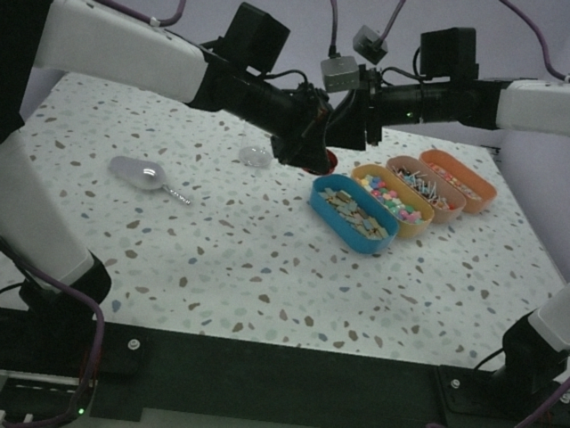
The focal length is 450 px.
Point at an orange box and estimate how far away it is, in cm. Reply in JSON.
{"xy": [468, 181], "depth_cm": 105.6}
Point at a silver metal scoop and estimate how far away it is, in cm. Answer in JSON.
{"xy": [138, 174], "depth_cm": 81.3}
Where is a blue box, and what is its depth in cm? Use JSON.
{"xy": [342, 182], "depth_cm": 92.8}
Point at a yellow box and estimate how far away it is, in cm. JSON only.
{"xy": [427, 211], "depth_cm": 91.2}
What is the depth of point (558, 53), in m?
1.100
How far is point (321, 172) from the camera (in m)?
0.660
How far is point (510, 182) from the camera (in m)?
1.201
